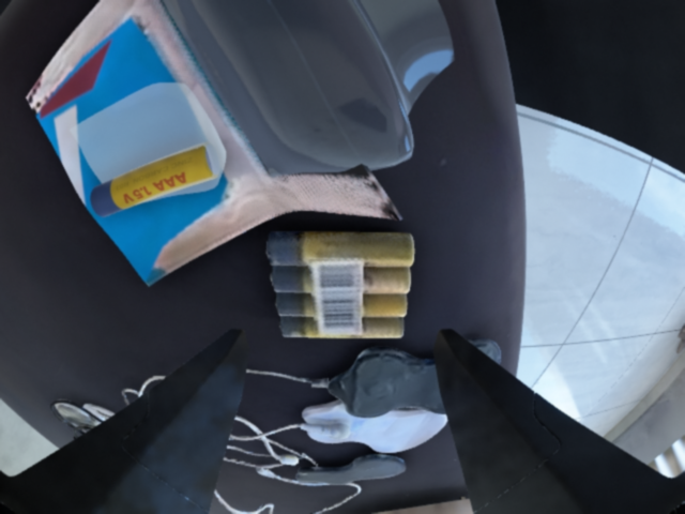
[request] Is it the battery packaging @ (112, 152) or the surface at (510, 42) that's closer to the camera?
[reply] The battery packaging @ (112, 152).
[request] Camera distance of the surface at (421, 226)? (in mm)
[reply] ~99 mm.
[request] Find the depth of the surface at (55, 208). (in mm)
[reply] ~91 mm.
[request] i need the depth for the surface at (9, 199)
(in mm)
[reply] ~87 mm.
